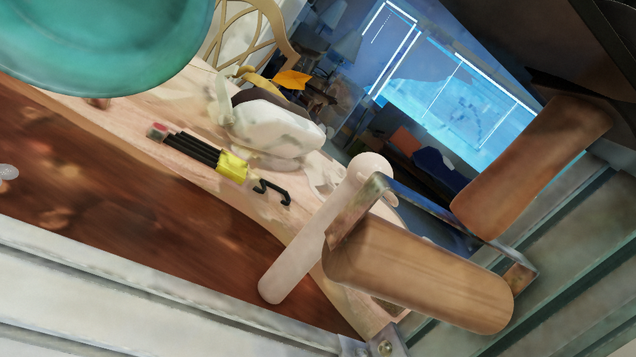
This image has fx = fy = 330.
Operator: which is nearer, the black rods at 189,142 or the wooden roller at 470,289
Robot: The wooden roller.
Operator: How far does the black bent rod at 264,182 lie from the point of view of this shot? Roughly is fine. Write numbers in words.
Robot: Forty-nine centimetres.
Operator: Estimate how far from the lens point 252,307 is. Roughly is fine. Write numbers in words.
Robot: Twenty-four centimetres.
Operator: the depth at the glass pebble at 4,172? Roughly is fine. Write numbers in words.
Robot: Twenty-four centimetres.
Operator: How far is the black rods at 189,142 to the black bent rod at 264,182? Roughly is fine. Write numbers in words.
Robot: Twelve centimetres.
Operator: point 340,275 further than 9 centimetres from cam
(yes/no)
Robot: Yes.
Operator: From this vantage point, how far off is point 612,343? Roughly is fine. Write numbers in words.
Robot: Eighteen centimetres.
